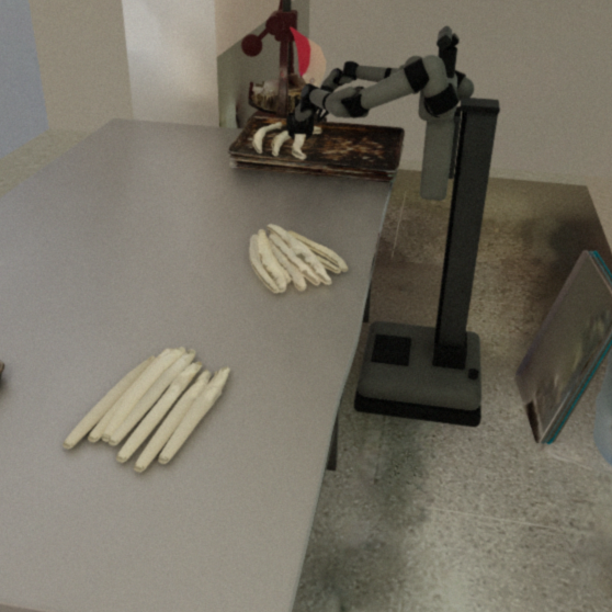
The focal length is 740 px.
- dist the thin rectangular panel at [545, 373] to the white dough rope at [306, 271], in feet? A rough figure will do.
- Between the thin rectangular panel at [545, 373] and the white dough rope at [306, 271], the distance is 4ft.
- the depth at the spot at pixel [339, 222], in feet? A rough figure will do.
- From the viewpoint of this photo, the spot at pixel [339, 222] is 8ft away.
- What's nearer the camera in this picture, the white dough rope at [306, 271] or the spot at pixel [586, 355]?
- For the white dough rope at [306, 271] versus the spot at pixel [586, 355], closer to the camera is the white dough rope at [306, 271].
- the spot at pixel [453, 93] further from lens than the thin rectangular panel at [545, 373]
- No.
